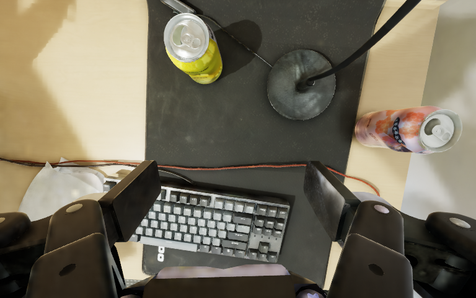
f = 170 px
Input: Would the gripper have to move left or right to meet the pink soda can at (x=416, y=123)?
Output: Right.
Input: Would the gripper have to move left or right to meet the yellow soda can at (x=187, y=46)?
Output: Left.
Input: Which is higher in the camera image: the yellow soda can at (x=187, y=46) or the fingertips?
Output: The yellow soda can at (x=187, y=46).
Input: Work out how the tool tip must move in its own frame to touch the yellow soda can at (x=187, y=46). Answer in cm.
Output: Left 5.7 cm; up 9.2 cm; forward 13.5 cm.
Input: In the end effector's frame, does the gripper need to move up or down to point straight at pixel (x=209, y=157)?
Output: Down.
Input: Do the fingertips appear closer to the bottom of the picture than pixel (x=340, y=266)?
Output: No.
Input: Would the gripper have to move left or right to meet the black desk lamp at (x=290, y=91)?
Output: Right.
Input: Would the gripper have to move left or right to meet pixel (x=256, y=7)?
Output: Right.
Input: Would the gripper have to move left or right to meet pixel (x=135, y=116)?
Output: Left.
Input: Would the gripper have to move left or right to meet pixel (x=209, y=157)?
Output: Left.
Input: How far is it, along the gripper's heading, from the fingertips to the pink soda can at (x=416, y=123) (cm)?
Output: 11.6 cm.
